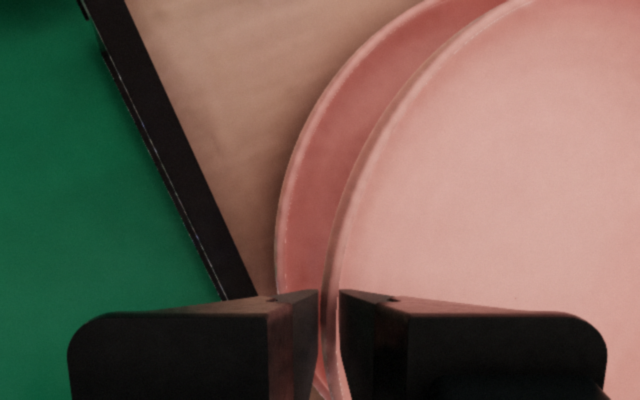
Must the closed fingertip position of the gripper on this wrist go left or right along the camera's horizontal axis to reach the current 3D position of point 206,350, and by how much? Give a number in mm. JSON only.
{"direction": "left", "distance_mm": 19}

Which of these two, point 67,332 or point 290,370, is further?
point 67,332

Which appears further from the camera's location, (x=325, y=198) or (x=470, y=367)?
(x=325, y=198)

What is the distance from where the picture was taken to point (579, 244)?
0.20 metres

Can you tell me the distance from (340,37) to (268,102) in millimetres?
39

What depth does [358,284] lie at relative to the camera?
0.16 m

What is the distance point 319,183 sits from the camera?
0.629 ft

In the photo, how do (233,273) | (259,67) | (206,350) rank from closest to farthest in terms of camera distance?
(206,350) < (233,273) < (259,67)

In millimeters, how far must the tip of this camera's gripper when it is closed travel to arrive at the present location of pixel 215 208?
46

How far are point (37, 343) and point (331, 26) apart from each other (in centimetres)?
27.2

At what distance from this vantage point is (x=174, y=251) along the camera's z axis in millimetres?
333

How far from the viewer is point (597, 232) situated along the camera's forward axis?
0.21m

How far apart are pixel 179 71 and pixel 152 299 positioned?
0.21 meters

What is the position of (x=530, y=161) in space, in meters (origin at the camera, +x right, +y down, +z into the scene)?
(0.080, -0.015, 0.184)

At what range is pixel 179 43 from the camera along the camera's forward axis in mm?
170

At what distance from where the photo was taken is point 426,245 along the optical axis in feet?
0.57

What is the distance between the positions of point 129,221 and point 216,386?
27.0cm

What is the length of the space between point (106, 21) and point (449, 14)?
4.91 inches

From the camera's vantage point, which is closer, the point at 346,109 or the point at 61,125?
the point at 346,109

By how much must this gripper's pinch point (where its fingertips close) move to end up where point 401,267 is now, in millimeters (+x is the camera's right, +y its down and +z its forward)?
(26, -5, 27)

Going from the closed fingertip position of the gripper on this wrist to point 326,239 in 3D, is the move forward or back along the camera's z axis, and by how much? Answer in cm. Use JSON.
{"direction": "forward", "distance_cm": 5.8}

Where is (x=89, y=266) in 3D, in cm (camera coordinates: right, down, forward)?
(-14.9, 4.3, 31.4)

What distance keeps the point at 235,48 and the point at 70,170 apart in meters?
0.17

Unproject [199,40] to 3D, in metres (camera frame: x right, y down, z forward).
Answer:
(-0.043, -0.057, 0.173)

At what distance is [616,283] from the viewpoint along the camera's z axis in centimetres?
21.7

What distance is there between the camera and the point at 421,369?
0.07 meters

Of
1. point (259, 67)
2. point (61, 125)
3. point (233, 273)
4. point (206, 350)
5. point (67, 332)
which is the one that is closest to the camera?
point (206, 350)
